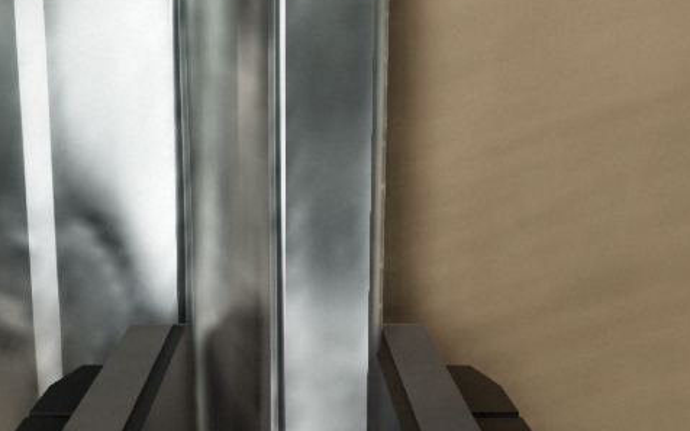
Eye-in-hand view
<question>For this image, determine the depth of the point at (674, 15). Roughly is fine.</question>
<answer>3 inches.</answer>
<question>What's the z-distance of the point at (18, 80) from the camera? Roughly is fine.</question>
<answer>3 inches.</answer>
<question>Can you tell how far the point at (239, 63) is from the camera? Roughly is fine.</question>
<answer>3 inches.</answer>
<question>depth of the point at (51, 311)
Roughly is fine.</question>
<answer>3 inches.</answer>
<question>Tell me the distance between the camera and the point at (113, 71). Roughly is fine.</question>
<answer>3 inches.</answer>
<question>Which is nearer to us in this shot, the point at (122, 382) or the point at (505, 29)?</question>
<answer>The point at (122, 382).</answer>
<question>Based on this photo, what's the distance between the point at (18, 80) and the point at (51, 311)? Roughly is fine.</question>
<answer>1 inch.</answer>
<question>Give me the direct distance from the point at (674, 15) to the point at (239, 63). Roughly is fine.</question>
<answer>2 inches.</answer>
